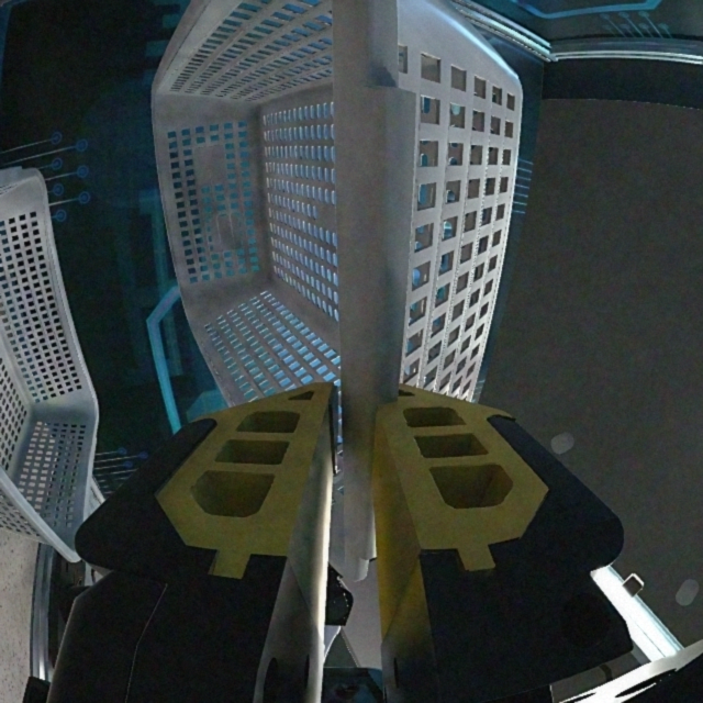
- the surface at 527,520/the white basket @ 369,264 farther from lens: The white basket @ 369,264.
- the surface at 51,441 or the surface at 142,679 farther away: The surface at 51,441.
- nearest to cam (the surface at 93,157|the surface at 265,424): The surface at 265,424.
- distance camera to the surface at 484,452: 0.052m.
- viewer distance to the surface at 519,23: 0.420m.
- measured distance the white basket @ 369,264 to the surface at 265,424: 0.039m.
